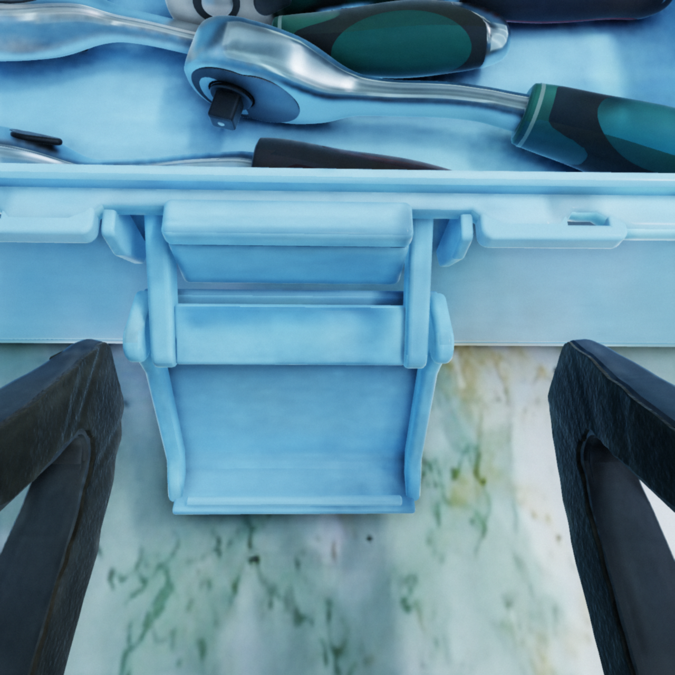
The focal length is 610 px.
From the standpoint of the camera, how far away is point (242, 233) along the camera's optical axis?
0.081m

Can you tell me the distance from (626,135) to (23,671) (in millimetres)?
158

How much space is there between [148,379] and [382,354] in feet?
0.129

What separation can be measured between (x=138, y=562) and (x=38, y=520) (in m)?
0.057

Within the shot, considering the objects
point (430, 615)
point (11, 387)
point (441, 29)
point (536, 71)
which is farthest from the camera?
point (536, 71)

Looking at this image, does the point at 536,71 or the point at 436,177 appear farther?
the point at 536,71

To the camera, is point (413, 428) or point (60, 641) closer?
point (60, 641)

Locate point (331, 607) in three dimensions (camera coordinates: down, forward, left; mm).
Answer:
(58, 130, 1)

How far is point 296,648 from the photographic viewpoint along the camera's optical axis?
0.416 feet

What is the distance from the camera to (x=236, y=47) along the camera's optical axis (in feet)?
0.481

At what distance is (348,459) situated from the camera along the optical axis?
12.1 centimetres

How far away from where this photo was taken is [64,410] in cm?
7.5

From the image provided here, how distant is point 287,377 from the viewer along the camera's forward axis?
107mm

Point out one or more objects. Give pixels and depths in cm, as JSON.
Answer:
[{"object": "green handled ratchet wrench", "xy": [623, 134], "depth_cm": 14.8}]

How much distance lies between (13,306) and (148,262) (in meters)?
0.055

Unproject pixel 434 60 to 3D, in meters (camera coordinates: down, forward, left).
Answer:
(-0.075, 0.164, -0.026)

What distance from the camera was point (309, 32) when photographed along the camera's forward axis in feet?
0.535

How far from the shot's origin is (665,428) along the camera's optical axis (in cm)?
6.2
